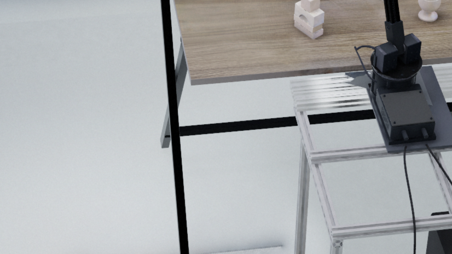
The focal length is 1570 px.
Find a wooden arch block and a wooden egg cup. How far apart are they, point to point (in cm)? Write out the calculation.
Wooden arch block: at (315, 18), depth ≈ 332.0 cm
Wooden egg cup: at (432, 6), depth ≈ 338.0 cm
Difference across the image ≈ 25.3 cm
Depth difference = 338.0 - 332.0 = 6.0 cm
Distance = sqrt(difference across the image^2 + depth difference^2) = sqrt(25.3^2 + 6.0^2) = 26.0 cm
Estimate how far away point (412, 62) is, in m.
3.147
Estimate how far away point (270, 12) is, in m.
3.418
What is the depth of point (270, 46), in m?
3.326
